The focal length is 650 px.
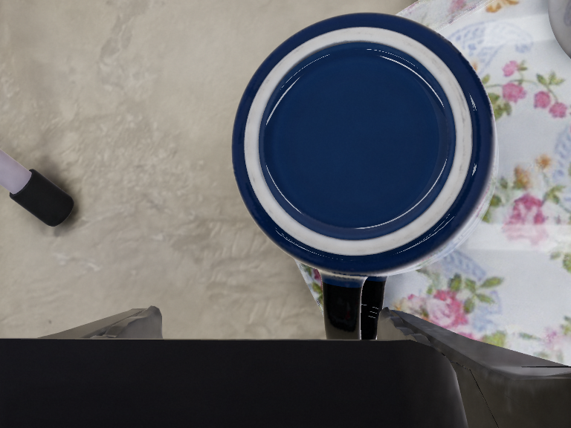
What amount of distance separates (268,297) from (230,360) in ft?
0.912

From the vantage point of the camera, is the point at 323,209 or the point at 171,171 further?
the point at 171,171

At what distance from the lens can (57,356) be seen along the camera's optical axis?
0.073 ft

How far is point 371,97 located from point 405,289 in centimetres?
10.6

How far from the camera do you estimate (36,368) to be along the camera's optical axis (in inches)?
0.86

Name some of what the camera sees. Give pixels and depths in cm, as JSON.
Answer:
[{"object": "tripod", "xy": [21, 188], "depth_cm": 30.6}, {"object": "blue mug", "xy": [333, 130], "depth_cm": 20.3}]

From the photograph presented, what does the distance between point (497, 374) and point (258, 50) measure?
24.9 centimetres

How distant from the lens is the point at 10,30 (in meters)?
0.340

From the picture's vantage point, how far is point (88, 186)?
0.325 meters

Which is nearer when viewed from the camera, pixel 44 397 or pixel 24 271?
pixel 44 397

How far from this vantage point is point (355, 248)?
197 mm

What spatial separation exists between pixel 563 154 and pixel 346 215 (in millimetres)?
114

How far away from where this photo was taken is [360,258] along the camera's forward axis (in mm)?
197

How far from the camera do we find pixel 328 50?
202mm

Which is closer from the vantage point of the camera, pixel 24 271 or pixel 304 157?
pixel 304 157

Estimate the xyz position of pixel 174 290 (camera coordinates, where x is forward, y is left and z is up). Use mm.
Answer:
(310, 53, -36)

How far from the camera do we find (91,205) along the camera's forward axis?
32.4cm

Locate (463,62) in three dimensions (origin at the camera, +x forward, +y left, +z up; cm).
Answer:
(19.3, -5.3, 4.5)
